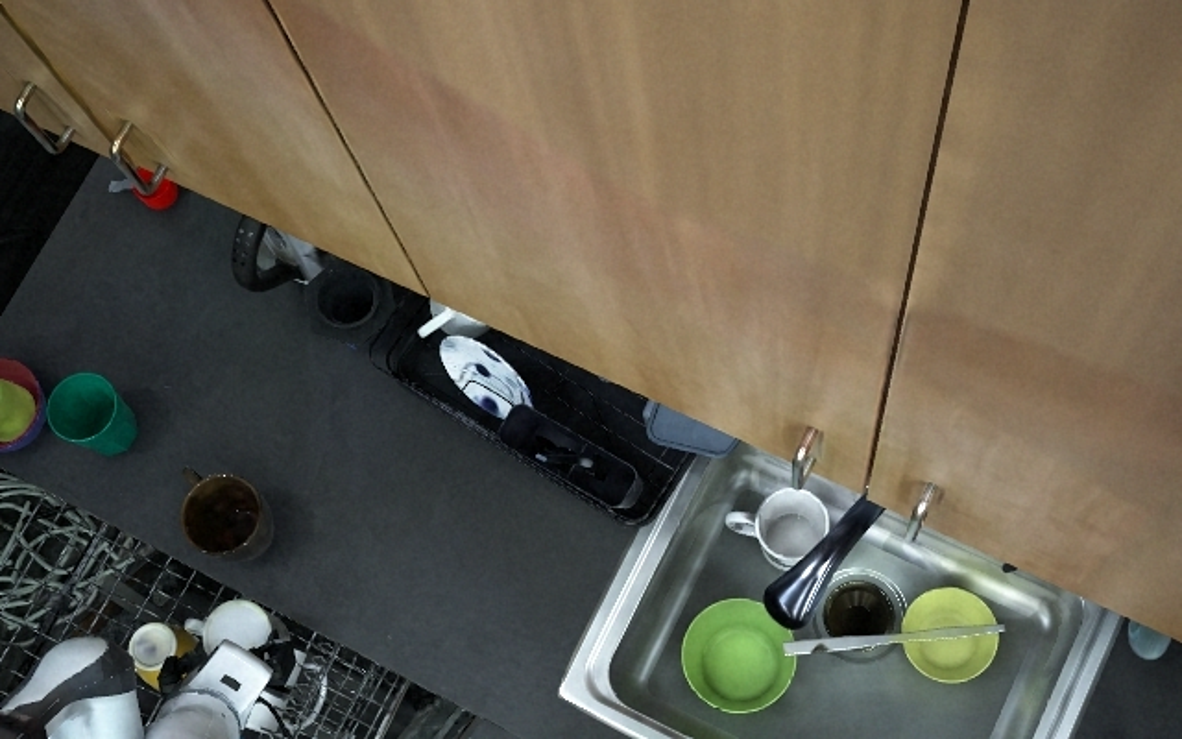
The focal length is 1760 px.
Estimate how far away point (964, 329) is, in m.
1.096
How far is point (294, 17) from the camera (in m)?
1.161
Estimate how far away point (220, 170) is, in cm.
163.8
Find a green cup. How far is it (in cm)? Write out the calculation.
Location: (91, 411)
Edges: (82, 444), (106, 380)
Size in the image = √((106 - 82)² + (444 - 380)²) = 68 px
Actual size ≈ 8.5 cm
Distance = focal length · actual size / size in the image = 1760 · 8.5 / 68 = 220.0 cm
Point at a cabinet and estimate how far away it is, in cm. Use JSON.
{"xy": [30, 82], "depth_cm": 165.0}
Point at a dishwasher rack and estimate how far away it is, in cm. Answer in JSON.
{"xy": [60, 603], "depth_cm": 249.1}
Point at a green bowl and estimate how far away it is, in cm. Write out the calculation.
Location: (754, 660)
Edges: (696, 615), (779, 698)
Size in the image = √((779 - 696)² + (698 - 615)²) = 117 px
Actual size ≈ 13.9 cm
Distance = focal length · actual size / size in the image = 1760 · 13.9 / 117 = 209.1 cm
